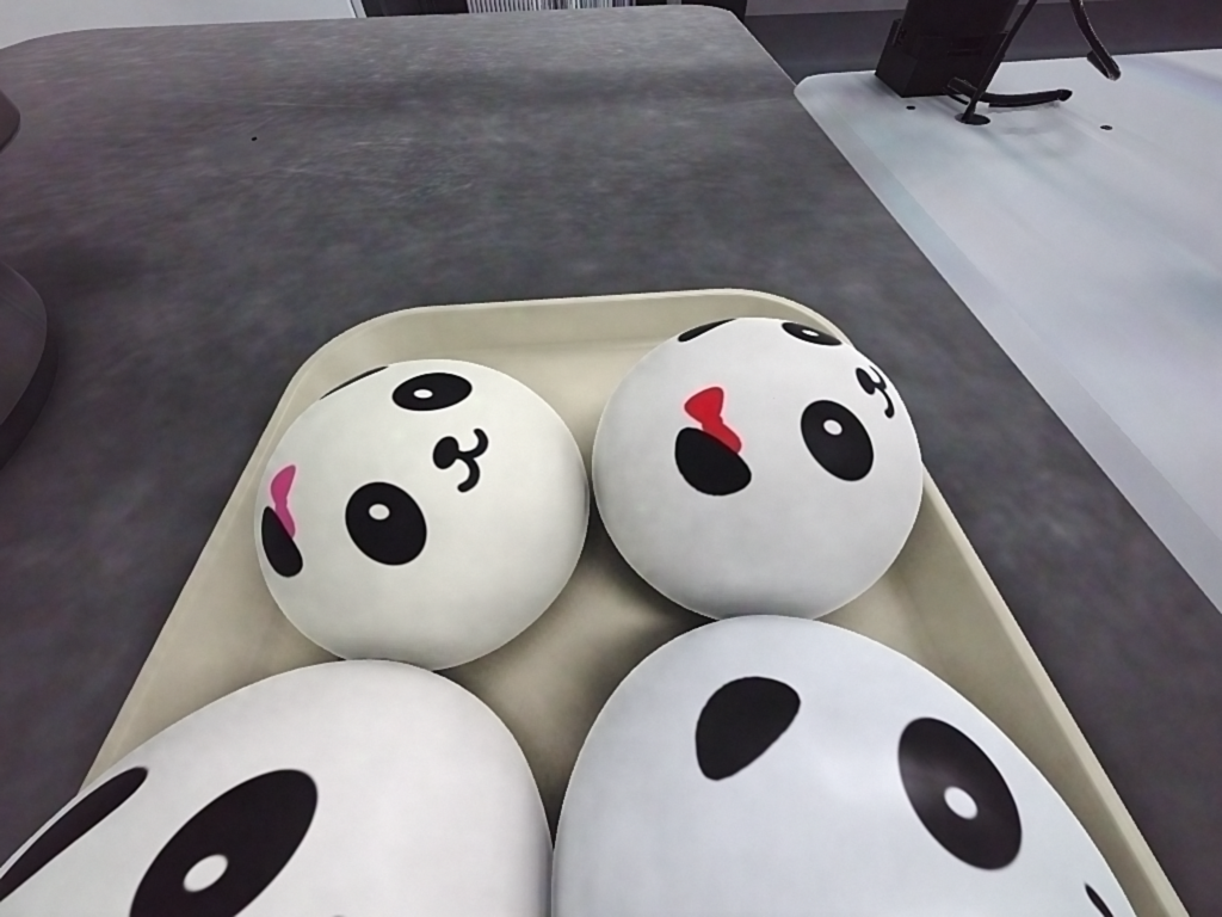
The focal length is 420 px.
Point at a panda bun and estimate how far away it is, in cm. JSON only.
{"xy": [448, 557], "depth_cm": 7.0}
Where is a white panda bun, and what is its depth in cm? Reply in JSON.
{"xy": [779, 448], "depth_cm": 6.7}
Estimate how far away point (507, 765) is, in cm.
6.2
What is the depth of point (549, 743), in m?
0.084
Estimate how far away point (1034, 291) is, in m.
0.163
